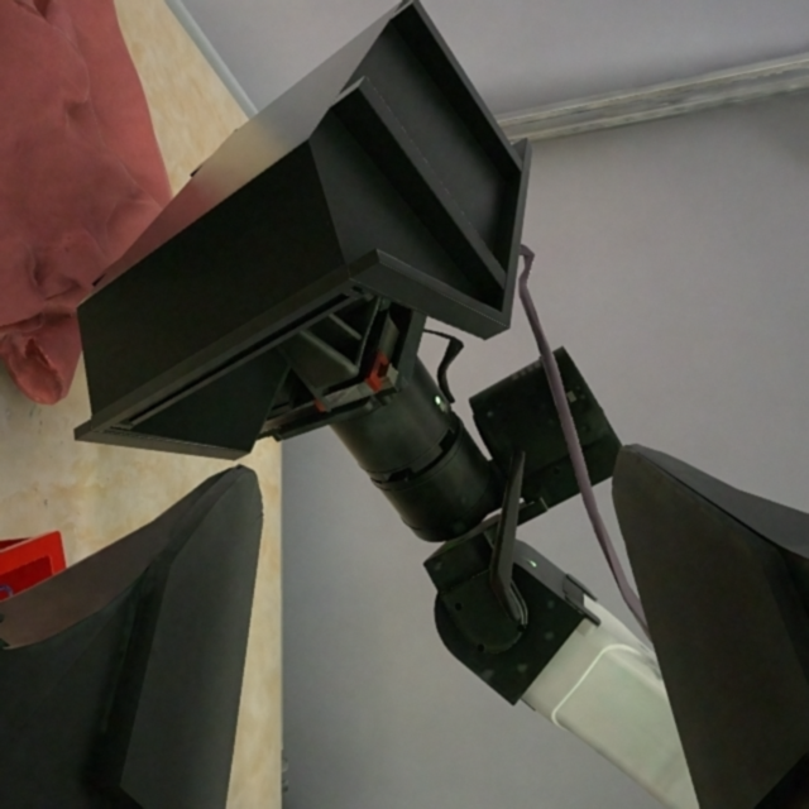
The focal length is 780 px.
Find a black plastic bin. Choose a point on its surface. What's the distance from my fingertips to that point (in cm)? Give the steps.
Where the fingertips would meet: at (434, 443), depth ≈ 14.3 cm
Black plastic bin: at (355, 148), depth ≈ 21.5 cm
Ahead = object depth − fingertip depth = 21.5 − 14.3 = 7.2 cm
Right of the fingertips ≈ -1.9 cm
Down from the fingertips ≈ -7.8 cm
Total distance = √(ahead² + right² + down²) = √(7.2² + (-1.9)² + (-7.8)²) = 10.8 cm
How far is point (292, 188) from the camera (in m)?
0.20
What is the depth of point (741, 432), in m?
0.76
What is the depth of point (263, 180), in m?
0.20
